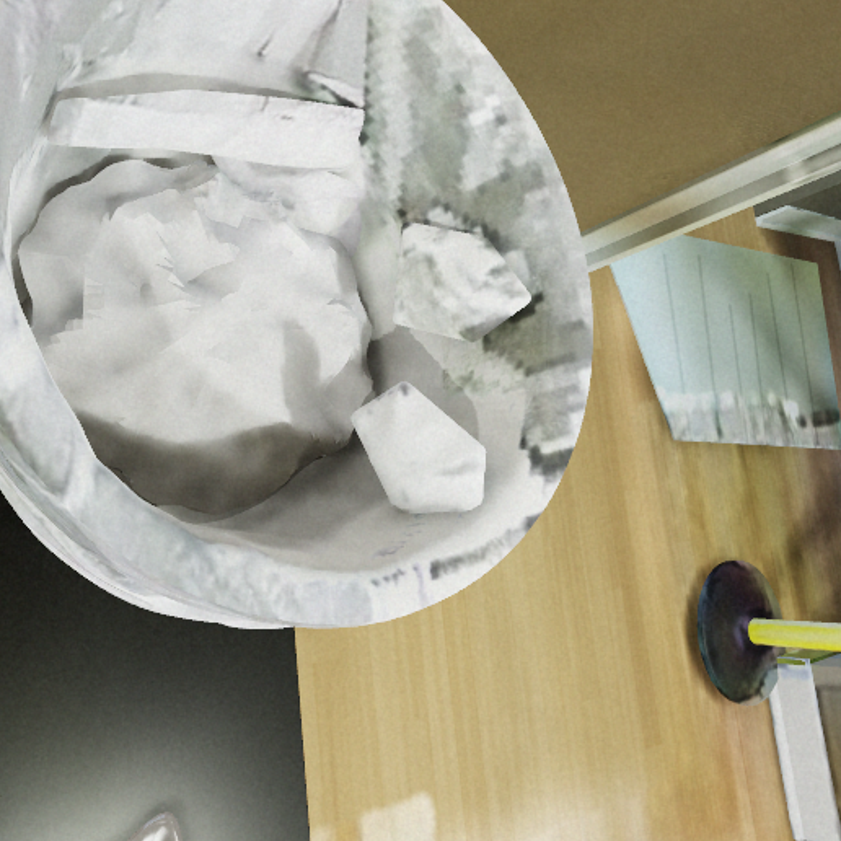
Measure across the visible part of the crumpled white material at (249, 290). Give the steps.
Physical size ≈ 18.7 cm
Edge pixels: (247, 94), (253, 503)
Apparent size = √((253 − 247)² + (503 − 94)²) = 409 px
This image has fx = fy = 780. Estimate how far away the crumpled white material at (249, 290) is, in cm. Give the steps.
Distance from the camera = focal length × physical size / apparent size = 780 × 18.7 / 409 = 35.7 cm
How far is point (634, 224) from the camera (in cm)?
117.8
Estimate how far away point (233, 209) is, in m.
0.398
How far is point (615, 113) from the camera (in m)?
0.860
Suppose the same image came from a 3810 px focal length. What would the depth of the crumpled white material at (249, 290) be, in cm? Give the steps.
Distance from the camera = focal length × physical size / apparent size = 3810 × 18.7 / 409 = 174.2 cm
